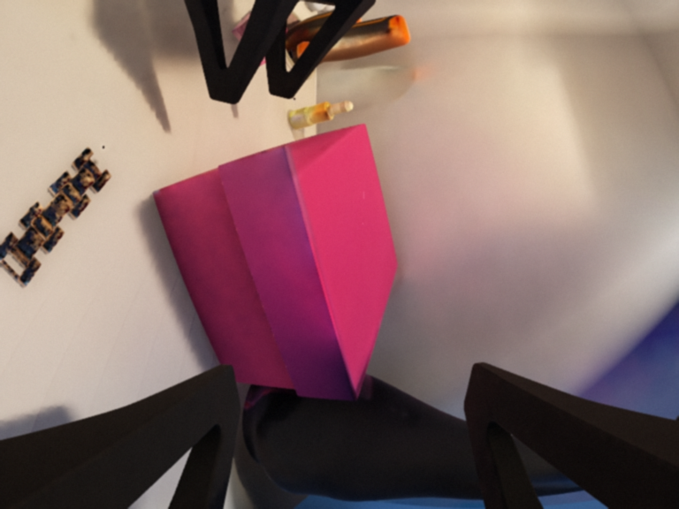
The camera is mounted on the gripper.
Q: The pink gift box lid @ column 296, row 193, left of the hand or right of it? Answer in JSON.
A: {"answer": "left"}
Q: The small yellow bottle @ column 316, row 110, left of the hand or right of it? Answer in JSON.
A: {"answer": "left"}
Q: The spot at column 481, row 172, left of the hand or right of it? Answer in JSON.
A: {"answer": "right"}
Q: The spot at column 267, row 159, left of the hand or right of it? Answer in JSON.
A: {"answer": "left"}
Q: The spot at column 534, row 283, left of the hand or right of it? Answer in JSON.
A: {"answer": "right"}
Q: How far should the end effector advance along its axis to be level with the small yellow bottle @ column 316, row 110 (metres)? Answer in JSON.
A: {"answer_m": 0.21}
